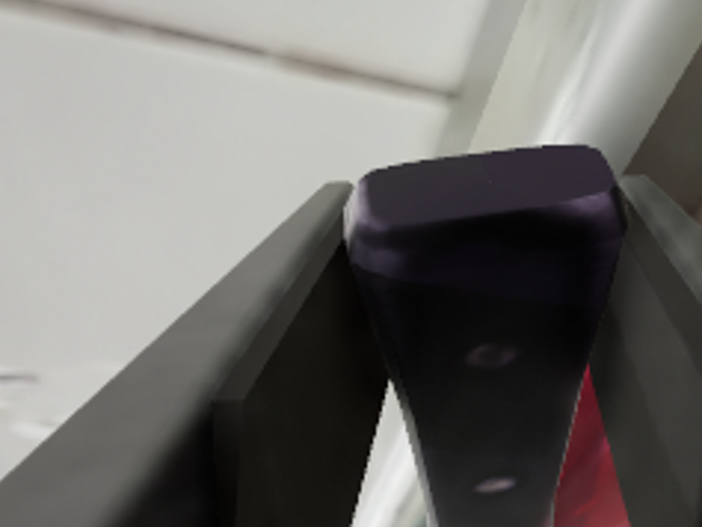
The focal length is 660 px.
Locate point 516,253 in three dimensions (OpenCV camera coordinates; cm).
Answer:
(1.7, -0.1, 6.4)

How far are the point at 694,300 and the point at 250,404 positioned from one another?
34mm

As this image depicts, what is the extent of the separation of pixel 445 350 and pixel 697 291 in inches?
1.24

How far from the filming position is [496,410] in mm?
84

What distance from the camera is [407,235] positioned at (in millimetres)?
64

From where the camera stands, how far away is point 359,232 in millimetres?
66

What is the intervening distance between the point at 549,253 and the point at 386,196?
0.056 feet

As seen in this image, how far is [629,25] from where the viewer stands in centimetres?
8.7

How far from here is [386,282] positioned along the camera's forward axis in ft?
0.219

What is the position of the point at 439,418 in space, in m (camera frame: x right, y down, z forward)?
(0.012, 0.020, 0.085)

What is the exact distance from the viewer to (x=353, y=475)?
0.073m

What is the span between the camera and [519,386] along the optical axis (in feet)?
0.265

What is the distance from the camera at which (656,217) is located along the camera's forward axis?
0.215 feet
